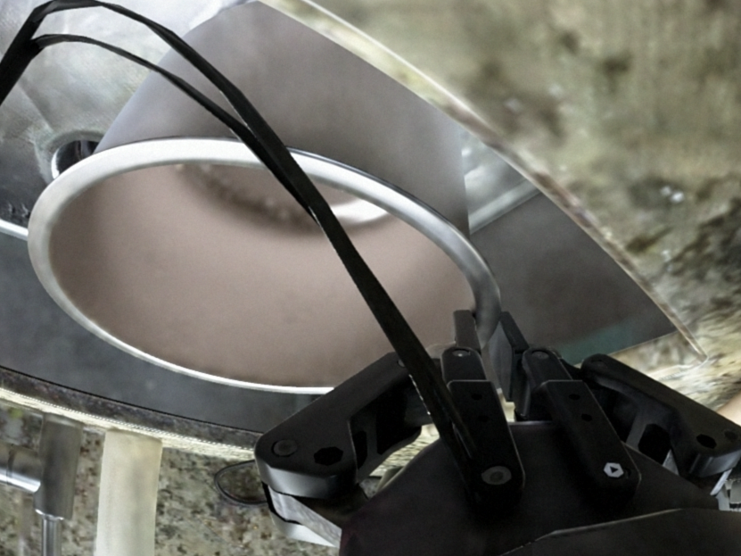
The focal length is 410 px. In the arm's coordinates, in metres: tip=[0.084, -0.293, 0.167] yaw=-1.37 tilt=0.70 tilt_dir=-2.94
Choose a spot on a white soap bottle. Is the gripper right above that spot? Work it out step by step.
White soap bottle: at (115, 532)
Going straight down, the gripper lands at: (462, 135)
Offset right in the image: about -0.300 m
Offset up in the image: about -0.185 m
Image right, in the arm's axes = (cos(yaw), sin(yaw)) = (cos(-1.37), sin(-1.37)) = (0.199, -0.980)
Image up, in the arm's axes = (-sin(yaw), cos(yaw)) = (0.980, 0.199)
Move = offset right * image right + offset up * image up = -0.300 * (0.199, -0.980) + (-0.185) * (0.980, 0.199) = (-0.241, 0.257) m
Goal = tip + move = (0.084, -0.293) + (-0.241, 0.257) = (-0.157, -0.036) m
Length of the move = sqrt((-0.241)^2 + 0.257^2) = 0.352 m
Lined up (within 0.02 m)? 0.352 >= 0.02, so no
